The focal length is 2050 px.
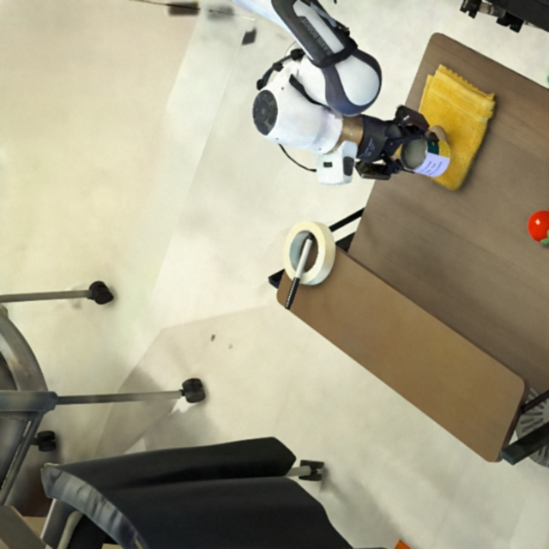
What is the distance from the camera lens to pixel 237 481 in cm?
439.4

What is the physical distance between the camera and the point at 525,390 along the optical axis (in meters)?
3.183

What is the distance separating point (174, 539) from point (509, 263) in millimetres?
992

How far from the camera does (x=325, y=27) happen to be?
309.4 cm

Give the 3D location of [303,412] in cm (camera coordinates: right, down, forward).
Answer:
(6.8, 32.8, 486.9)

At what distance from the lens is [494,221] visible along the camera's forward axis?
345.0cm

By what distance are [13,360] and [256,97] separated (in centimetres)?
196.3

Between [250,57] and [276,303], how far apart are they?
0.654 metres

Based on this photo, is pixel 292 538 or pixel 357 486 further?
pixel 357 486

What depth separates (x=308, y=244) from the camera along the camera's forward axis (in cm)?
358.8

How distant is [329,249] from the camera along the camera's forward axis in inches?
139.66

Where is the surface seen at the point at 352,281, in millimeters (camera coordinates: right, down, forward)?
(135, 13, 3513)

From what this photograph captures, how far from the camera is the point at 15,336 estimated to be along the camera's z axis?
16.705ft

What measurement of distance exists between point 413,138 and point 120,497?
1.118m

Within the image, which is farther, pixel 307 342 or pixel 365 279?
pixel 307 342

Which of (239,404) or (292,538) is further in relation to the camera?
(239,404)

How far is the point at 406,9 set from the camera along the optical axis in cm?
475.1
